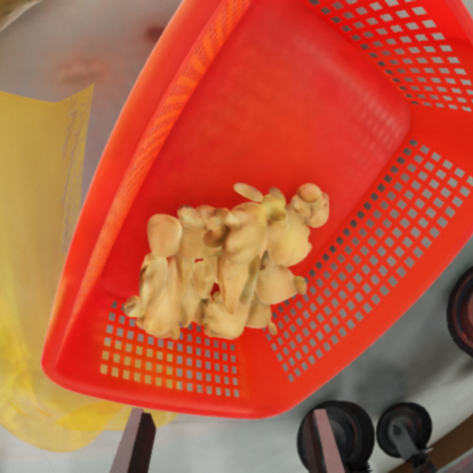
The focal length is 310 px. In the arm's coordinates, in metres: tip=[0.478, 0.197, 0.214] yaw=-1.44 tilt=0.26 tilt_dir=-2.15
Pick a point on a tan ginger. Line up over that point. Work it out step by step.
Tan ginger: at (165, 239)
Where the gripper would land: (193, 228)
Gap right in the image ≈ -0.019 m
Gap up in the image ≈ -0.001 m
Image right, in the arm's axes = (cos(yaw), sin(yaw)) = (cos(-1.44), sin(-1.44)) = (0.130, -0.991)
Image up, in the arm's axes = (-sin(yaw), cos(yaw)) = (0.991, 0.130)
Move = gap right · image right + gap up · image up = -0.019 · (0.130, -0.991) + (-0.001) · (0.991, 0.130) = (-0.003, 0.019) m
Goal = tip + move = (0.478, 0.197) + (-0.003, 0.019) = (0.475, 0.216) m
Length of the move = √((-0.003)² + 0.019²) = 0.019 m
Lined up to begin with (within 0.02 m)? 0.019 < 0.02, so yes
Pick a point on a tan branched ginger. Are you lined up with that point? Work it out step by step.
Tan branched ginger: at (238, 223)
Where the gripper would land: (193, 228)
Gap right in the image ≈ 0.030 m
Gap up in the image ≈ 0.007 m
Image right, in the arm's axes = (cos(yaw), sin(yaw)) = (cos(-1.44), sin(-1.44)) = (0.130, -0.991)
Image up, in the arm's axes = (-sin(yaw), cos(yaw)) = (0.991, 0.130)
Move = gap right · image right + gap up · image up = 0.030 · (0.130, -0.991) + 0.007 · (0.991, 0.130) = (0.011, -0.029) m
Goal = tip + move = (0.478, 0.197) + (0.011, -0.029) = (0.489, 0.168) m
Length of the move = √(0.011² + (-0.029)²) = 0.031 m
Lined up (within 0.02 m)? 0.031 ≥ 0.02, so no
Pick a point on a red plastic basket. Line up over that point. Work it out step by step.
Red plastic basket: at (243, 114)
Where the gripper would land: (193, 228)
Gap right in the image ≈ 0.042 m
Gap up in the image ≈ 0.072 m
Image right, in the arm's axes = (cos(yaw), sin(yaw)) = (cos(-1.44), sin(-1.44)) = (0.130, -0.991)
Image up, in the arm's axes = (-sin(yaw), cos(yaw)) = (0.991, 0.130)
Move = gap right · image right + gap up · image up = 0.042 · (0.130, -0.991) + 0.072 · (0.991, 0.130) = (0.077, -0.032) m
Goal = tip + move = (0.478, 0.197) + (0.077, -0.032) = (0.555, 0.165) m
Length of the move = √(0.077² + (-0.032)²) = 0.083 m
Lined up to begin with (within 0.02 m)? 0.083 ≥ 0.02, so no
